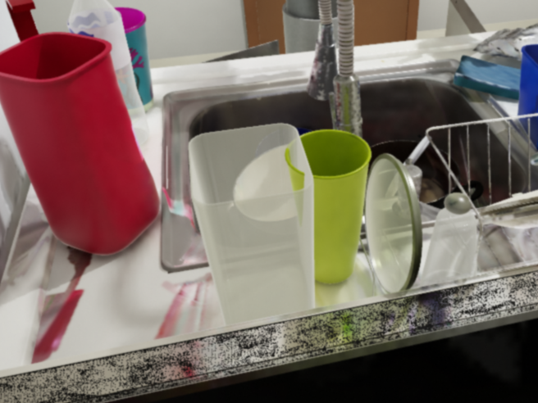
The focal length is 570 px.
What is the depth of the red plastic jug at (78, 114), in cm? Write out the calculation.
Real span: about 10.9 cm
Opposite edges: (14, 142), (122, 96)
Span in the image = sqrt((122 - 14)^2 + (142 - 96)^2) = 117 px
Distance = focal length * real span / span in the image = 570 * 10.9 / 117 = 53.1 cm
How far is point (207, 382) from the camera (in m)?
0.516
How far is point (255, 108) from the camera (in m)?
0.919
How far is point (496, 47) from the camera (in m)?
0.984
